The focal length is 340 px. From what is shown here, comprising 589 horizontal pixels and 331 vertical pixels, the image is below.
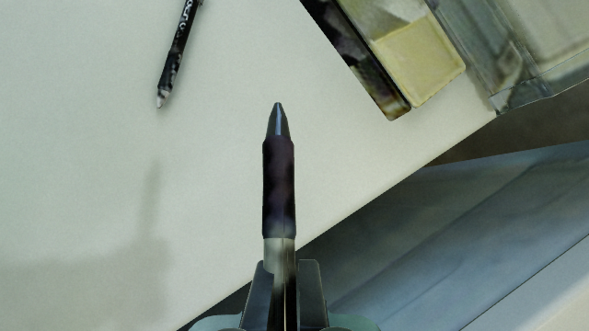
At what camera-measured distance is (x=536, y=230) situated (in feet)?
1.020

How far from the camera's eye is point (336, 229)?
769 millimetres

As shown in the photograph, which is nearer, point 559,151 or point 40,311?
point 40,311

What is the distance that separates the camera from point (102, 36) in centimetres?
27.4

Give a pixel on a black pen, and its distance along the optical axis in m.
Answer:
(187, 10), 0.273 m

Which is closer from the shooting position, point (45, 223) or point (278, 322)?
point (278, 322)

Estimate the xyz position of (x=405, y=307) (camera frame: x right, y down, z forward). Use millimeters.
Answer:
(102, 130, 312)

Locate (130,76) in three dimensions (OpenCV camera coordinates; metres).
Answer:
(-0.132, -0.071, 0.274)

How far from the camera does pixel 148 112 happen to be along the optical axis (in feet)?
0.896

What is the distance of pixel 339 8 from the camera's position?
297 millimetres

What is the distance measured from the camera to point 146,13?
27.9cm

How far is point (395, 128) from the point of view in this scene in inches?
11.70

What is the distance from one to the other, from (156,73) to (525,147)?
961mm

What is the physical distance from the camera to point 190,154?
0.274 metres

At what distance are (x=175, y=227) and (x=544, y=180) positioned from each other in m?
0.413

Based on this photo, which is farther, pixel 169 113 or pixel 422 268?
pixel 422 268

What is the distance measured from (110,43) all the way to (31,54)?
0.194 ft

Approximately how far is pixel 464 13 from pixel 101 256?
1.162 ft
